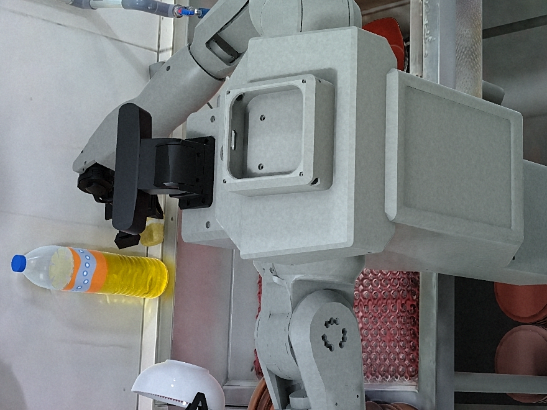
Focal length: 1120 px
The red perforated mat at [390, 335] sits 2.1 metres from the camera.
